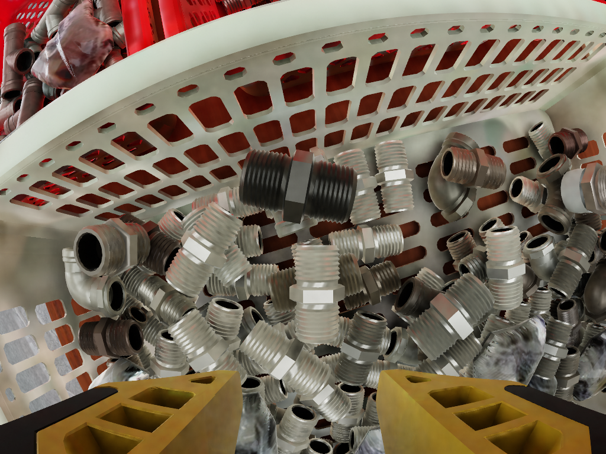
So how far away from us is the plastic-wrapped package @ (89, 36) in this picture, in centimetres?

~15.5 centimetres.

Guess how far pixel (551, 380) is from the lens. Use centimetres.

~13.0 centimetres.

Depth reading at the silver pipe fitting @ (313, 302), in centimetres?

~12.3 centimetres.

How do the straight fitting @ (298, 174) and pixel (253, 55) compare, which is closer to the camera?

Pixel (253, 55).

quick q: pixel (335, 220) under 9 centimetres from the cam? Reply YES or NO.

NO.

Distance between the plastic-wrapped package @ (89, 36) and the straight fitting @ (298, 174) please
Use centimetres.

~19.8 centimetres.

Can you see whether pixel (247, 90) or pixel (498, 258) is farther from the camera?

Pixel (247, 90).

